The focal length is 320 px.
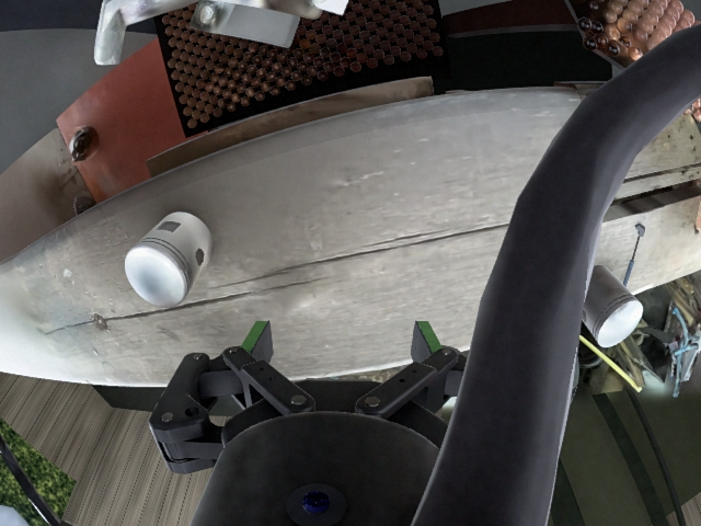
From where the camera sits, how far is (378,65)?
483mm

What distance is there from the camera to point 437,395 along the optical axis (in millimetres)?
137

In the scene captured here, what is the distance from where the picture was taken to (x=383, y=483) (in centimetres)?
5.4

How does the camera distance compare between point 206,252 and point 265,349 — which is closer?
point 265,349

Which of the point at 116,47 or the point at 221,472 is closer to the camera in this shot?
the point at 221,472

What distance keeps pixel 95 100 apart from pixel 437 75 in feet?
3.126

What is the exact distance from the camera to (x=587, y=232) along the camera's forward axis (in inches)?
1.96

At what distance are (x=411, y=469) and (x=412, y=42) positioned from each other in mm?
586

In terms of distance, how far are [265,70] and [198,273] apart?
15.56 inches

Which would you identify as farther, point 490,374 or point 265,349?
point 265,349

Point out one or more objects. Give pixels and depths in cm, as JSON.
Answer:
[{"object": "brown bead mat", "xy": [252, 68], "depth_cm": 47.1}, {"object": "shiny rounded component", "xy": [80, 138], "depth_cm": 68.4}, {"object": "silver piston", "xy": [167, 244], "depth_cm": 24.4}]

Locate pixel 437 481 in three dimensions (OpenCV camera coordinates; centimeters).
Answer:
(1.2, 3.1, 3.7)

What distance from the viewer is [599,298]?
0.943 ft

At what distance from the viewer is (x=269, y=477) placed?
0.178ft

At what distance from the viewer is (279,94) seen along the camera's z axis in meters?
0.510

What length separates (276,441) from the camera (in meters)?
0.065

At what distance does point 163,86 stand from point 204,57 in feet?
1.138

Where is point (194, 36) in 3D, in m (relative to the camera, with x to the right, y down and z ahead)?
(-0.277, -0.401, 0.431)
